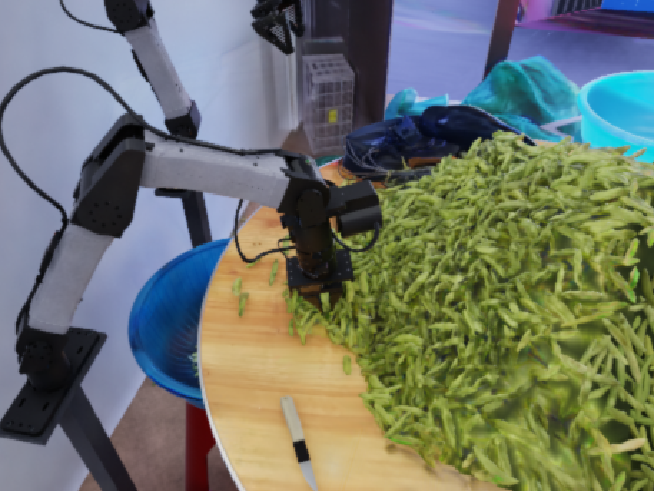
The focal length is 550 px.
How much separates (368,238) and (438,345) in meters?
0.326

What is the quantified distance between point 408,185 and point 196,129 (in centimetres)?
47.7

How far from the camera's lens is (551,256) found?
79.0cm

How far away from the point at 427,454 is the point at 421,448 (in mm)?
11

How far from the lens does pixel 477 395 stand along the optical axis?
771 millimetres

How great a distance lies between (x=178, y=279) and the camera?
1.147 metres

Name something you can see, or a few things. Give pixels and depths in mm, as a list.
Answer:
- small knife (295, 430): 786 mm
- translucent crate (318, 70): 2583 mm

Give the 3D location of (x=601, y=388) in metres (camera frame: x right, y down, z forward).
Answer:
(0.360, 0.189, 0.734)

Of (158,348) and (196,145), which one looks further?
(158,348)

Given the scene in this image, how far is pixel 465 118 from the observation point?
1.309 m

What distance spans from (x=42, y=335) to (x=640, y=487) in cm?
82.9

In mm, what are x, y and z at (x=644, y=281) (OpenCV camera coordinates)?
(428, 49, 766)

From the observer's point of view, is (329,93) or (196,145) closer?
(196,145)

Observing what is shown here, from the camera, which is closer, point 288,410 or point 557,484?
point 557,484

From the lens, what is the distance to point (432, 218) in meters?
0.970

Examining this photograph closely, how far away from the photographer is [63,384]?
32.22 inches

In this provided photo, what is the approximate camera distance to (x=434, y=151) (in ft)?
4.347

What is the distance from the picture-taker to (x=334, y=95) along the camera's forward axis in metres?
2.604
